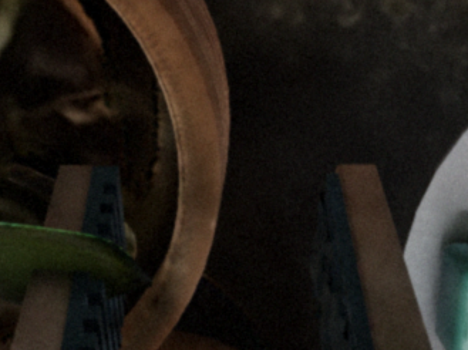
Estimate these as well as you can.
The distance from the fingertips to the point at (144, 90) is 28 mm.
